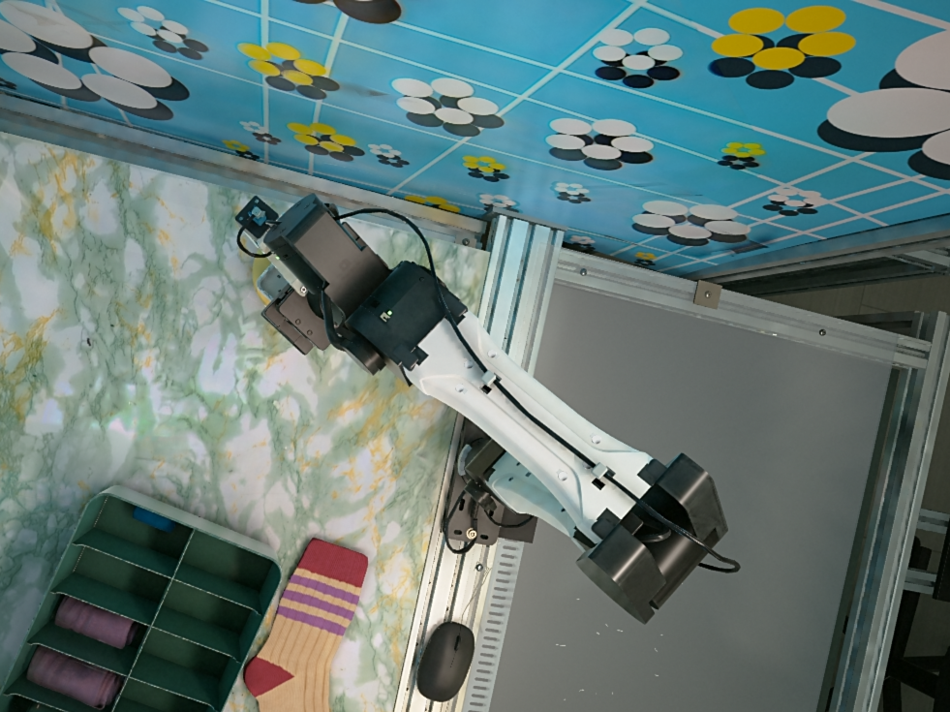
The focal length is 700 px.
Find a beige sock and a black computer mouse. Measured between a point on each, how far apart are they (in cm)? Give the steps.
Beige sock: at (298, 679), depth ≈ 85.9 cm
Black computer mouse: at (437, 662), depth ≈ 86.1 cm
Offset in the image plane ≈ 17.2 cm
Depth offset = 86.1 − 85.9 = 0.2 cm
Total distance = √(offset in the image plane² + depth offset²) = √(17.2² + 0.2²) = 17.2 cm
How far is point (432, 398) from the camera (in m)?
0.88
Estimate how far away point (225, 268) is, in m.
0.83
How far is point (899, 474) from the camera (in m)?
1.00
